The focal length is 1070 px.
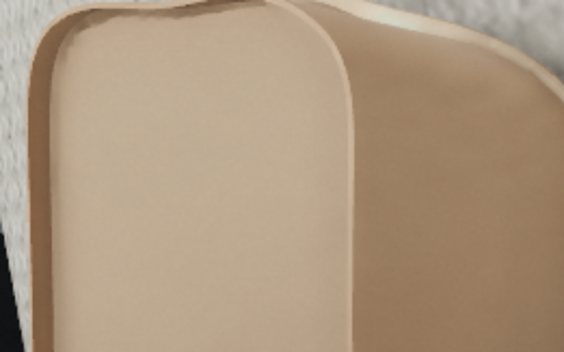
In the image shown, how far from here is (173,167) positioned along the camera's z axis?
0.21 metres

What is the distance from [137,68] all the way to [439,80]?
6.6 cm

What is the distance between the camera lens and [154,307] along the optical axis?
0.22m

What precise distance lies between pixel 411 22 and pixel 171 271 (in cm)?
7.3

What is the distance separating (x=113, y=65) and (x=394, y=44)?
0.218 ft

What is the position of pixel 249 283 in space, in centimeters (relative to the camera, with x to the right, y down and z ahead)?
(-0.6, 2.1, 20.3)

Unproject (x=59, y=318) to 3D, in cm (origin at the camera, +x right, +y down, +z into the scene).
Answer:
(-5.2, 3.3, 24.9)

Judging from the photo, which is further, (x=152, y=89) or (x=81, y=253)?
(x=81, y=253)

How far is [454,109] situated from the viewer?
18.6cm

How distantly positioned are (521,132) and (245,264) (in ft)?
0.19

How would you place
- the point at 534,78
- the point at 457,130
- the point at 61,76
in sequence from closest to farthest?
the point at 457,130 < the point at 534,78 < the point at 61,76

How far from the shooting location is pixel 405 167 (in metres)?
0.18

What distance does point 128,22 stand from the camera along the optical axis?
8.61 inches

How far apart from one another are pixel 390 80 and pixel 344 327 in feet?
0.14

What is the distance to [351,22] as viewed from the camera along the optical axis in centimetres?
18.5

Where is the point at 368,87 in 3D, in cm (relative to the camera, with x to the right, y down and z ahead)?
(1.4, -1.4, 17.5)

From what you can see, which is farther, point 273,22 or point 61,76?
point 61,76

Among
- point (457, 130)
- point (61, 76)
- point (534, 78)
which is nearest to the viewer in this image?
point (457, 130)

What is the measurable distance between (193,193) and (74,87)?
43 mm

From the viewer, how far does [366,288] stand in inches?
7.03

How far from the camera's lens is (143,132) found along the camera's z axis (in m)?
0.22

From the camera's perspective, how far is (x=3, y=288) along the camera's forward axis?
1.647 ft

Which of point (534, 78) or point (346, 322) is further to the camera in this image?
point (534, 78)
